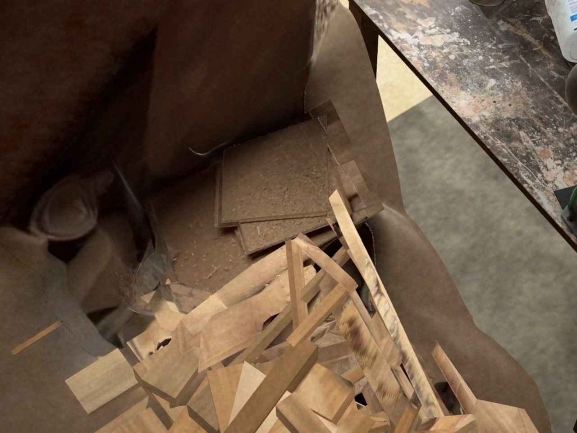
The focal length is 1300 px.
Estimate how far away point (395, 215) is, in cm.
300.2
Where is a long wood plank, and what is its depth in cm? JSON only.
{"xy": [336, 204], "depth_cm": 237.2}
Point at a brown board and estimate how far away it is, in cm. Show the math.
Pixel: (285, 164)
Endpoints: (222, 174), (328, 163)
Size in the image = √((328 - 222)² + (174 - 163)²) = 107 px
Physical size ≈ 23.2 cm
Distance from the camera = focal length × physical size / size in the image = 1300 × 23.2 / 107 = 281.9 cm
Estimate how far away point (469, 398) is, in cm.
210.8
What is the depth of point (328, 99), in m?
2.933
